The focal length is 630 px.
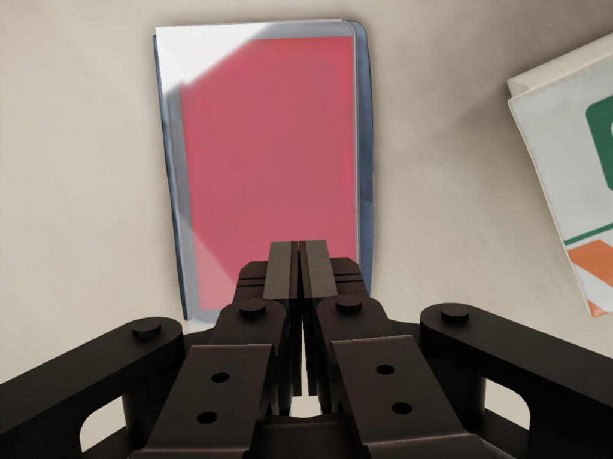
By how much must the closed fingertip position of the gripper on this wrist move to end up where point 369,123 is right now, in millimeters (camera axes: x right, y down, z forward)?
(27, -57, 98)

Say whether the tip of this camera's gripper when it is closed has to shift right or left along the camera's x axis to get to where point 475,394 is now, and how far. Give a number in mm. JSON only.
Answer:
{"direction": "right", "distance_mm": 30}

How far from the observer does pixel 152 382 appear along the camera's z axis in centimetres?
10.6

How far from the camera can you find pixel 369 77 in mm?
247

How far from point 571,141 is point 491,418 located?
0.410ft

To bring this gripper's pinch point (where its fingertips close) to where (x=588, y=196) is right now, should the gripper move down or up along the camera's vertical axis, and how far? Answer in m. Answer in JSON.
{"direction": "up", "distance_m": 0.025}

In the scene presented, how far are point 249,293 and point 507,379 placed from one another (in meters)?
0.058

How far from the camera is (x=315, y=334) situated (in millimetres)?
119

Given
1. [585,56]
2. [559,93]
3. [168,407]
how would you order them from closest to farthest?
1. [168,407]
2. [559,93]
3. [585,56]

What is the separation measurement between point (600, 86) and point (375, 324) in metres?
0.140

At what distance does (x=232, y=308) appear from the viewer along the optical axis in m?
0.117

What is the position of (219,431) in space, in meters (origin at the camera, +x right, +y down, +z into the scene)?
(-0.010, 0.024, 0.074)

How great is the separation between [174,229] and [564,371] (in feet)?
0.637

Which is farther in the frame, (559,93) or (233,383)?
(559,93)

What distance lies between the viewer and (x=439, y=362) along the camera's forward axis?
0.107 m

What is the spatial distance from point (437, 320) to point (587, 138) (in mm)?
129

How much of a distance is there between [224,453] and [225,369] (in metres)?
0.021

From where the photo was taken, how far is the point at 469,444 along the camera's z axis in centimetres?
6.6

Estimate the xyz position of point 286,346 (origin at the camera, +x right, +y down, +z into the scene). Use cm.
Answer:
(-0.4, 2.1, 11.5)

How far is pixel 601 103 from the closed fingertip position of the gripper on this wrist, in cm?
12.2

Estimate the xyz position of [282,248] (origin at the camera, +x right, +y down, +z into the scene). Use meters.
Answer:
(-0.006, 0.004, 0.149)

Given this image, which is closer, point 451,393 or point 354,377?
point 354,377

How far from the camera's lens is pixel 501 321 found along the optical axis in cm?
10.8

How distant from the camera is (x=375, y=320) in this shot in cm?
11.0

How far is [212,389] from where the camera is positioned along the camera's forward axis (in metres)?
0.082

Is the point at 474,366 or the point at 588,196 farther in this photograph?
the point at 588,196

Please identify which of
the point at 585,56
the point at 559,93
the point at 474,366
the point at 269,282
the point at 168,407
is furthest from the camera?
the point at 585,56
